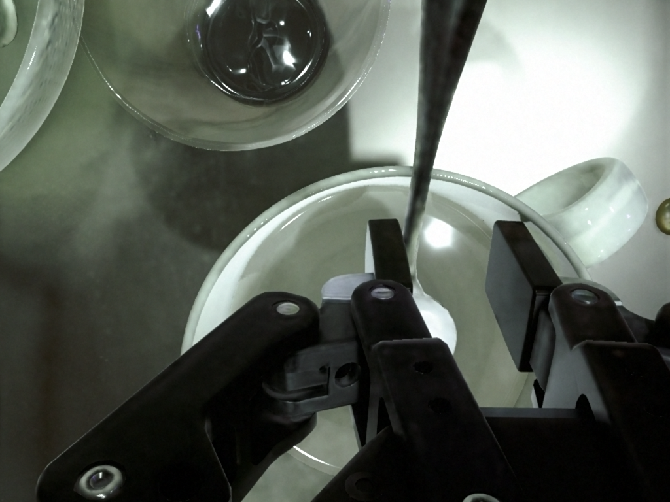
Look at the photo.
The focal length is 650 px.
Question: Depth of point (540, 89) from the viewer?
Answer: Somewhere near 9.0in.

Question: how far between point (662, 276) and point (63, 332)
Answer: approx 8.7in

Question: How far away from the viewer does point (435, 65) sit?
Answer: It's roughly 5.2in from the lens.

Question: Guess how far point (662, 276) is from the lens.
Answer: Around 9.4in.

